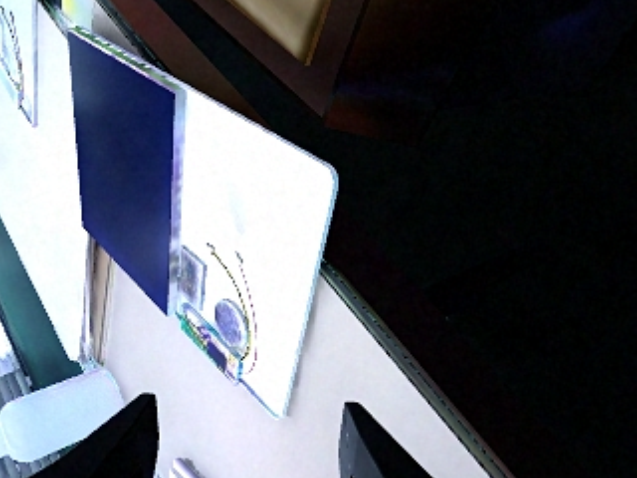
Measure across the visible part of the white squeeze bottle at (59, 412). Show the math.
Physical size ≈ 5.8 cm
Opposite edges: (49, 386), (72, 443)
Apparent size = sqrt((72 - 49)^2 + (443 - 386)^2) = 61 px
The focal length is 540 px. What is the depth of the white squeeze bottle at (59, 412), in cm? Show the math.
Distance from the camera = focal length * physical size / apparent size = 540 * 5.8 / 61 = 51.3 cm
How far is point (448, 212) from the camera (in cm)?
103.8
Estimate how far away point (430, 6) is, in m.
0.283
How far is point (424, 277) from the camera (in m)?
1.126
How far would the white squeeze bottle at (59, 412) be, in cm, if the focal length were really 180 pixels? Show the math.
Distance from the camera = focal length * physical size / apparent size = 180 * 5.8 / 61 = 17.1 cm
